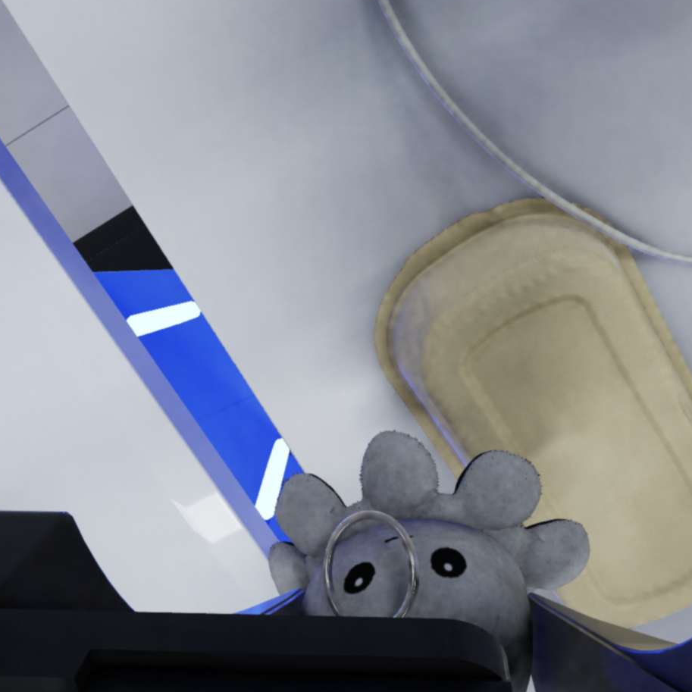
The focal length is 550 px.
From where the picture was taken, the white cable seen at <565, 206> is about 19.6 centimetres away.
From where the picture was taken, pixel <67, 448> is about 27.2 centimetres away.
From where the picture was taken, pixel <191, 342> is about 64.9 centimetres away.
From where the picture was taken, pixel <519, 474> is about 14.8 centimetres away.
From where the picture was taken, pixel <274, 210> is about 23.1 centimetres away.
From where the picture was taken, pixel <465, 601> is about 12.1 centimetres away.
